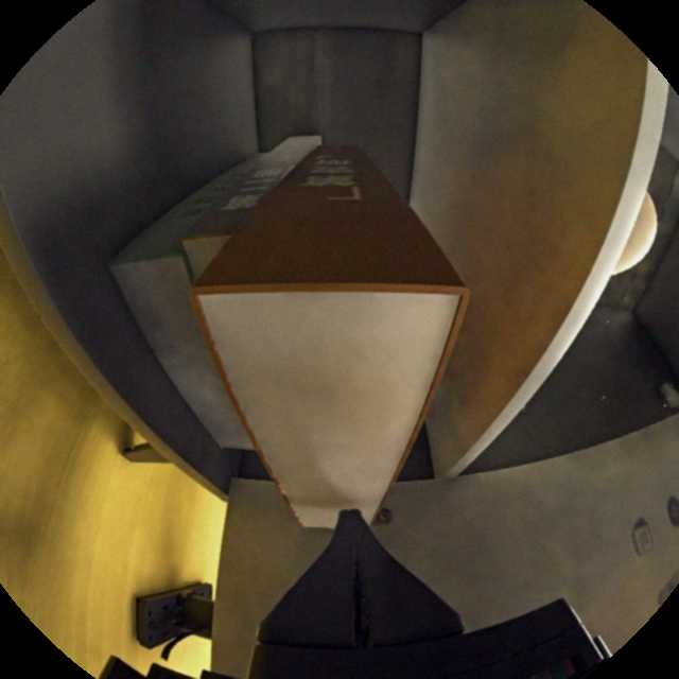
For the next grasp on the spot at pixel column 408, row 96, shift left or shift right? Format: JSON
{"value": "right"}

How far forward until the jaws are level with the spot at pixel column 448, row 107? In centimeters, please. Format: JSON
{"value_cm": 10.6}

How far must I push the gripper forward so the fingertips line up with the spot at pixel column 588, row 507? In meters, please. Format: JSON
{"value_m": 0.046}

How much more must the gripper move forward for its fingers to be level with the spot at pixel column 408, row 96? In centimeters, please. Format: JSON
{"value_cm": 18.1}

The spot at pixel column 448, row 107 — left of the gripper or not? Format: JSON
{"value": false}

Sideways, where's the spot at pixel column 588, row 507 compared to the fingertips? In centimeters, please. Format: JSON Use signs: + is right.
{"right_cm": 23.5}

